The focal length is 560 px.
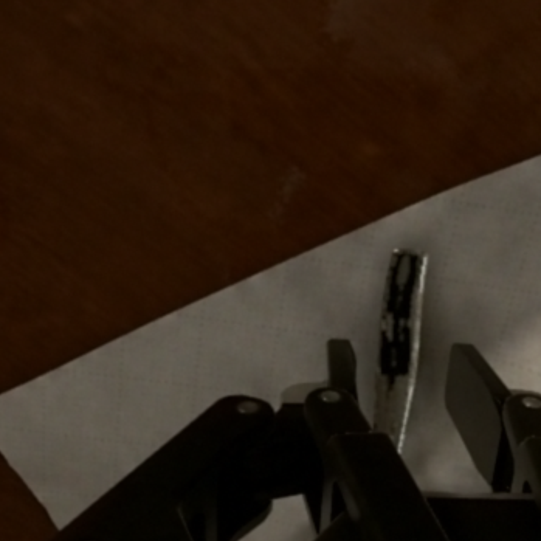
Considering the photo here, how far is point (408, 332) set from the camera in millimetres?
183

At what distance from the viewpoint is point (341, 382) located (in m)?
0.137

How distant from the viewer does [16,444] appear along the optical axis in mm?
207

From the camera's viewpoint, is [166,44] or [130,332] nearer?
[166,44]

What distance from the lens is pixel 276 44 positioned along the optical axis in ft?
0.557

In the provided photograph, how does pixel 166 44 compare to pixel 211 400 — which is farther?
pixel 211 400

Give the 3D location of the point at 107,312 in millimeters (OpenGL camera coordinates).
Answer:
(-55, -15, -195)

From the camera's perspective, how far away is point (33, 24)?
173mm

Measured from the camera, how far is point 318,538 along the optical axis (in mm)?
85

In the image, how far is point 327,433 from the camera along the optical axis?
0.109m

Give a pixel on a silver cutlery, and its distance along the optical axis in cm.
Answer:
(403, 358), 18.3 cm

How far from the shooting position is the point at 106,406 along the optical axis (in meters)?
0.202

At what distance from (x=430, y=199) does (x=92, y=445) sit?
0.485 feet

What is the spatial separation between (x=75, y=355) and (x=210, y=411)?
9.9 centimetres

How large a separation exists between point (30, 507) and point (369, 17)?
21.1 centimetres

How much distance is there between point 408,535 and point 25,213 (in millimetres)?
158

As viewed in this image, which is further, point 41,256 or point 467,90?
point 41,256

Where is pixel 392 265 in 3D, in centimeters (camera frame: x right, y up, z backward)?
(4.0, 0.1, -17.9)
